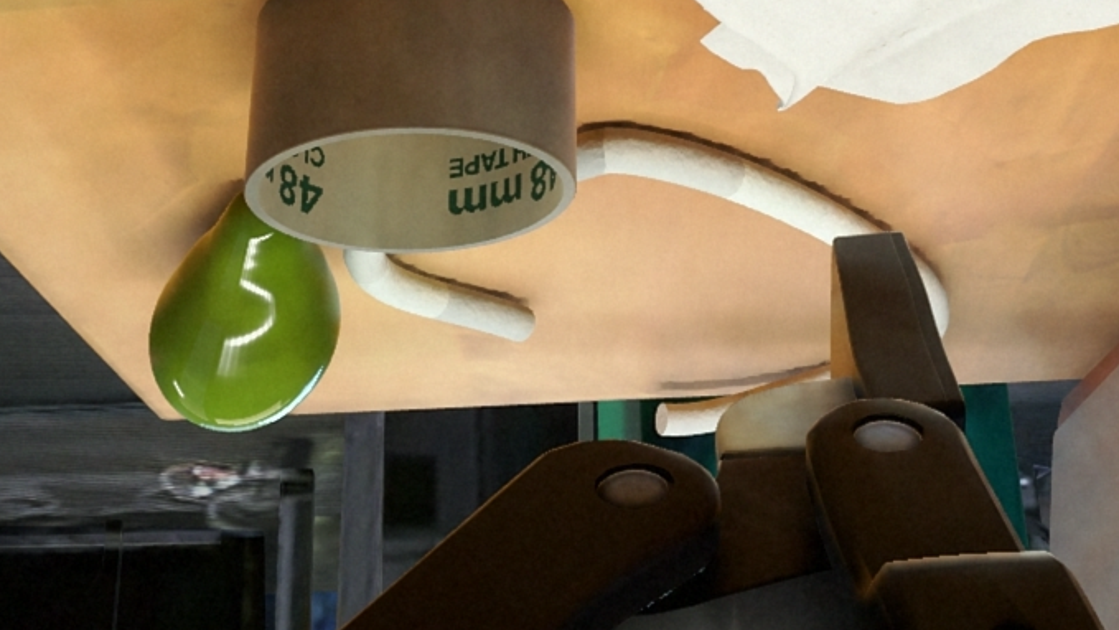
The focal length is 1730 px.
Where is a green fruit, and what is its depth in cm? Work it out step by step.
Position in the image: (284, 307)
Opposite edges: (171, 273), (319, 379)
Size in the image = sqrt((319 - 171)^2 + (379 - 273)^2) = 182 px
True size ≈ 6.1 cm
Distance = focal length * true size / size in the image = 1730 * 6.1 / 182 = 58.0 cm
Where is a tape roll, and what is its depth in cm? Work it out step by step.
Position in the image: (429, 86)
Opposite edges: (250, 103), (576, 103)
Size in the image = 576 - 250 = 326 px
True size ≈ 8.2 cm
Distance = focal length * true size / size in the image = 1730 * 8.2 / 326 = 43.5 cm
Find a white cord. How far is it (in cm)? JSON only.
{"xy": [706, 173], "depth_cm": 54.5}
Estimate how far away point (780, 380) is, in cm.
79.9
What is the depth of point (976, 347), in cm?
78.3
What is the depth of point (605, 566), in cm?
10.9
